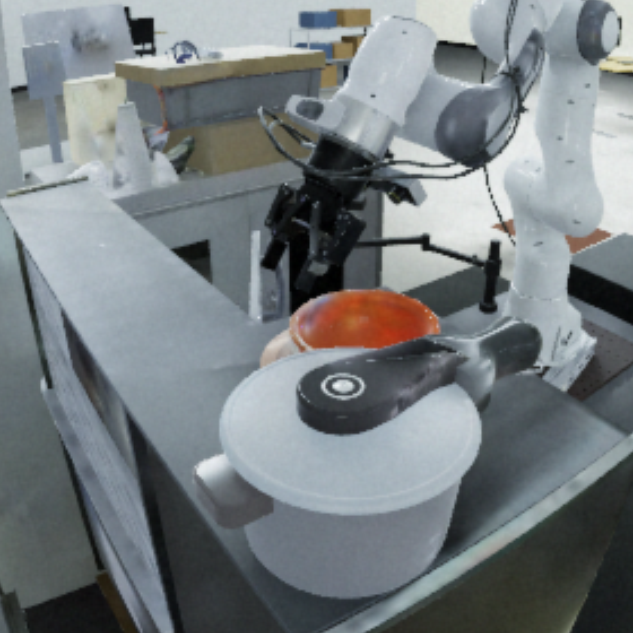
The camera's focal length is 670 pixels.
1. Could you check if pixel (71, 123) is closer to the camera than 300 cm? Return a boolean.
true
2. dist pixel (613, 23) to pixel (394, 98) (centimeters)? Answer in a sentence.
It's about 48.3 cm.
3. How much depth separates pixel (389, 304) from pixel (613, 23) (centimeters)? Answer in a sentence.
It's 38.3 cm farther away.
